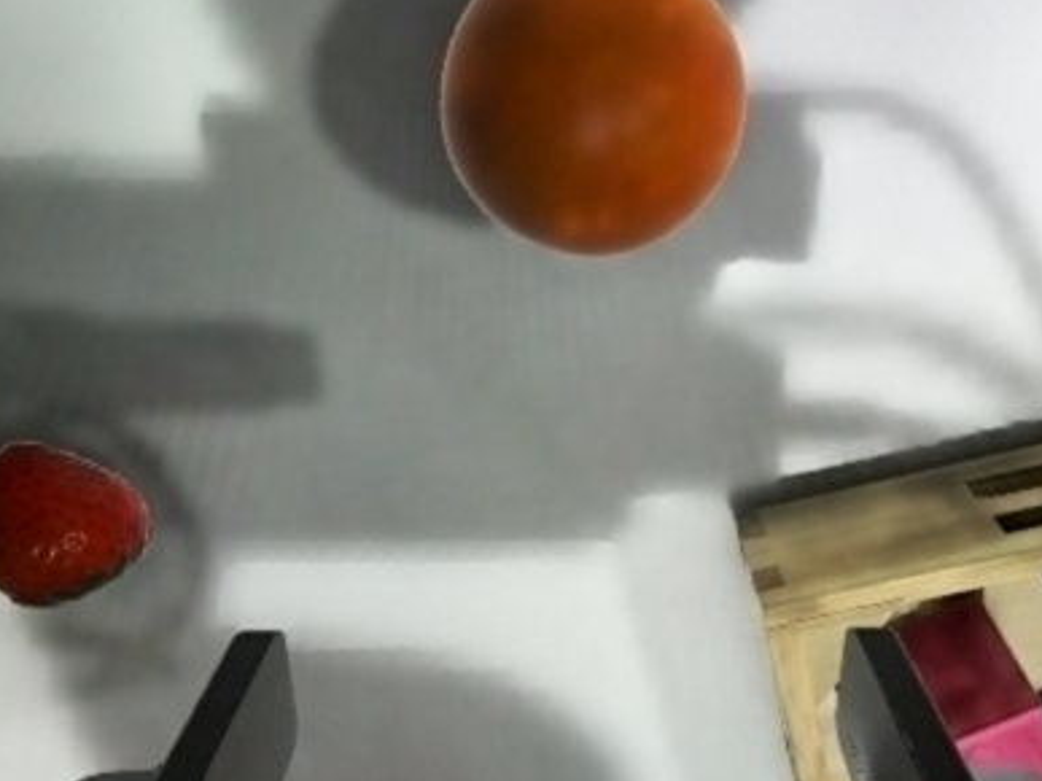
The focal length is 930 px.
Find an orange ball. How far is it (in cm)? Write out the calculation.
Position in the image: (612, 136)
Endpoints: (441, 95), (745, 95)
Span in the image = 745 - 441 = 304 px
Physical span ~ 6.6 cm
Distance from the camera = focal length * physical span / span in the image = 930 * 6.6 / 304 = 20.2 cm
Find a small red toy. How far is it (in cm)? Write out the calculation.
Position in the image: (63, 507)
Endpoints: (34, 608), (83, 460)
Span in the image = sqrt((83 - 34)**2 + (608 - 460)**2) = 156 px
Physical span ~ 4.4 cm
Distance from the camera = focal length * physical span / span in the image = 930 * 4.4 / 156 = 26.2 cm
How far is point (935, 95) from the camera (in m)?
0.250
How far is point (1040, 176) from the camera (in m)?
0.259
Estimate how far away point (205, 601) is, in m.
0.315
